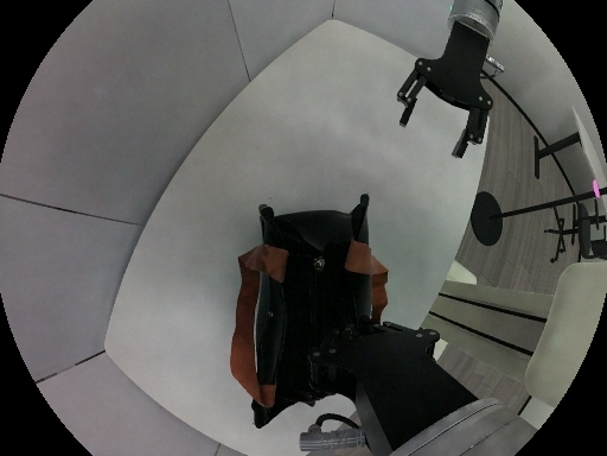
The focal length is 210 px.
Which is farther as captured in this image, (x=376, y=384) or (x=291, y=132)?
(x=291, y=132)

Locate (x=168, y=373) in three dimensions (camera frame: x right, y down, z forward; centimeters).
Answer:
(-30.0, 32.3, 33.1)

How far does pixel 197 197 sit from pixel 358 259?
0.33 m

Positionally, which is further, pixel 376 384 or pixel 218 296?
pixel 218 296

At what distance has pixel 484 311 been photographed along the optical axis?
40.8cm

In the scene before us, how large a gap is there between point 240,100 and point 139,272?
43.1 cm

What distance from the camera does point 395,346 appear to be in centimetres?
11.0

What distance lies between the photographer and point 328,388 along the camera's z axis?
0.335 feet

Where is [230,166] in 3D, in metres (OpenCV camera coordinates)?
(-0.139, -0.117, 0.380)

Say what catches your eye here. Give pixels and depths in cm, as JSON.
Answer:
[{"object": "black bag", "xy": [331, 285], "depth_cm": 18.0}]

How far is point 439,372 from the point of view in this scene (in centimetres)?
7.3

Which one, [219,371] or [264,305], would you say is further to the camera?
[219,371]

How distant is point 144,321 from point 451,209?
2.321ft

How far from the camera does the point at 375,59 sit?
42.2 cm

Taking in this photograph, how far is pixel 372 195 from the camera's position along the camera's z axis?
0.38 metres

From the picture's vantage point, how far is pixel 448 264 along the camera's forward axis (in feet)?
1.21

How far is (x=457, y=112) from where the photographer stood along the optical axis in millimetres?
413

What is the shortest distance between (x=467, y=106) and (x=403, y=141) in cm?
25.0
